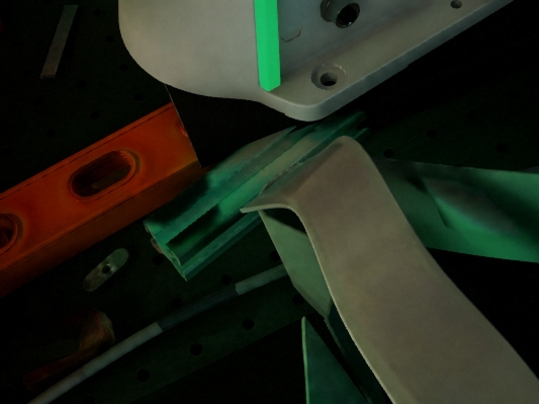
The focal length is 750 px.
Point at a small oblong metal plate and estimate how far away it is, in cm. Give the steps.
Position in the image: (94, 283)
Edges: (84, 289), (128, 251)
Apparent size = √((128 - 84)² + (289 - 251)²) = 58 px
True size ≈ 2.6 cm
Distance from the camera = focal length × true size / apparent size = 750 × 2.6 / 58 = 33.6 cm
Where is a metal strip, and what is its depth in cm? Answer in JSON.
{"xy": [58, 53], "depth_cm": 43.7}
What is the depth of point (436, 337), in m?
0.237
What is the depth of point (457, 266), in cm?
36.3
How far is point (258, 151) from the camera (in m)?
0.364
